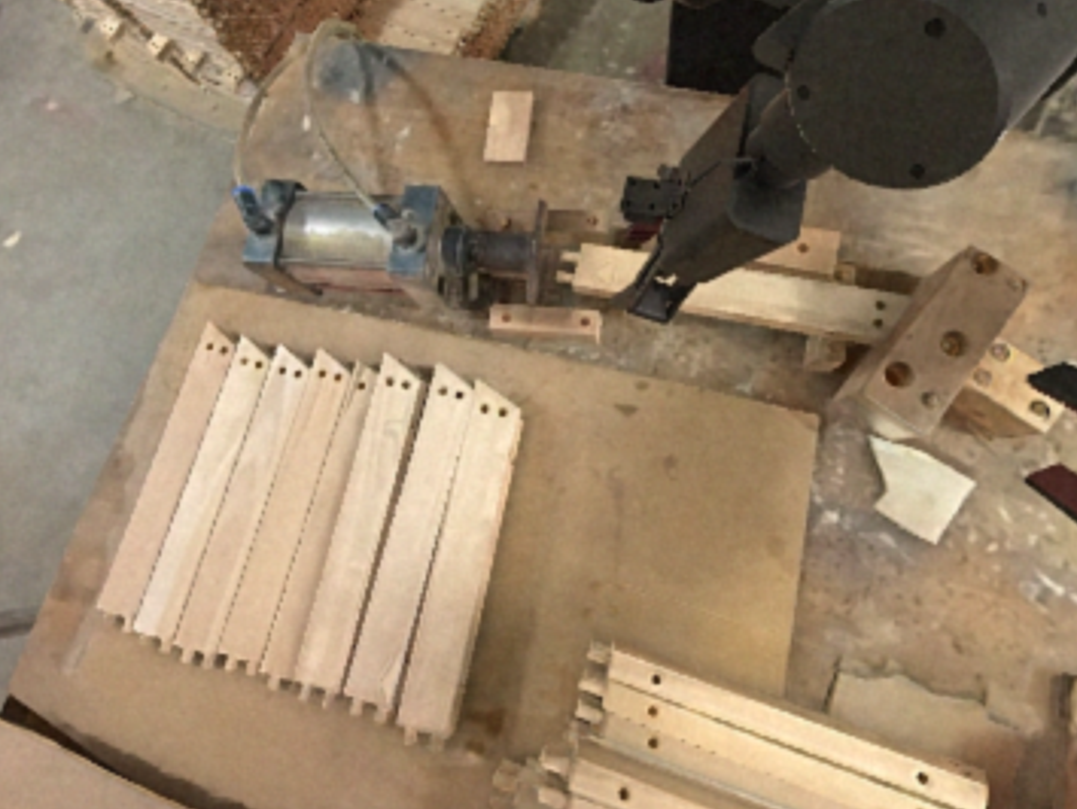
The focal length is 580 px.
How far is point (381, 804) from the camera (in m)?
0.49
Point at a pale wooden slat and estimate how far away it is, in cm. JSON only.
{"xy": [838, 302], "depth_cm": 50.0}
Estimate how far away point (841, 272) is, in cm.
53.1
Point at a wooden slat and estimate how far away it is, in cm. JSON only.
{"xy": [314, 418], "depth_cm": 57.2}
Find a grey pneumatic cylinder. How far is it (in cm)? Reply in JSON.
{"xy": [421, 247], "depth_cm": 52.1}
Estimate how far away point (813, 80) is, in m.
0.17
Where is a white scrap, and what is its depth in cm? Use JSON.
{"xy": [911, 500], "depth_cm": 49.5}
